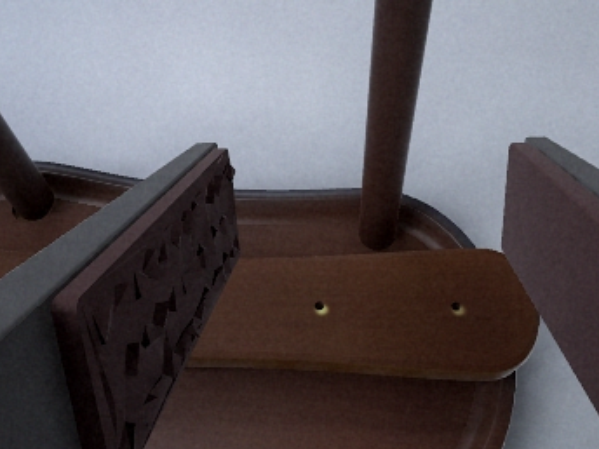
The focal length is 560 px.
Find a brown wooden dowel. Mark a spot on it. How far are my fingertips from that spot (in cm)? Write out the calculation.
Where the fingertips would meet: at (373, 200), depth ≈ 9.7 cm
Brown wooden dowel: at (403, 44), depth ≈ 14.8 cm
Forward = object depth - fingertip depth = 14.8 - 9.7 = 5.1 cm
Right of the fingertips ≈ 0.7 cm
Down from the fingertips ≈ -4.5 cm
Total distance = √(forward² + right² + down²) = √(5.1² + 0.7² + (-4.5)²) = 6.8 cm
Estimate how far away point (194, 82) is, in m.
0.267
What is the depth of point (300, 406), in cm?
19.8
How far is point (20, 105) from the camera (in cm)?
25.7
